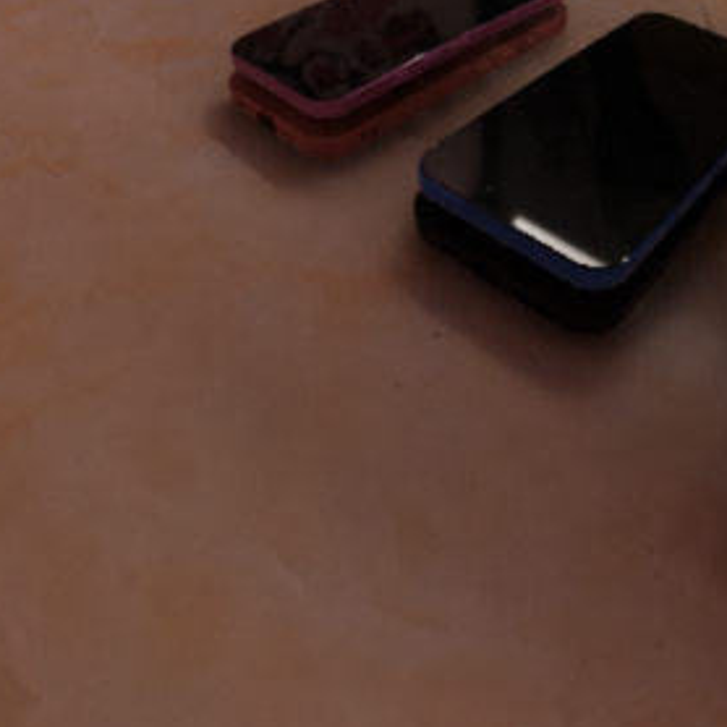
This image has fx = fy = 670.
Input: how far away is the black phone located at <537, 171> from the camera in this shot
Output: 18.0 cm
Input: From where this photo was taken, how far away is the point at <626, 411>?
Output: 16.2 cm
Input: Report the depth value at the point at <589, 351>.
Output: 17.4 cm
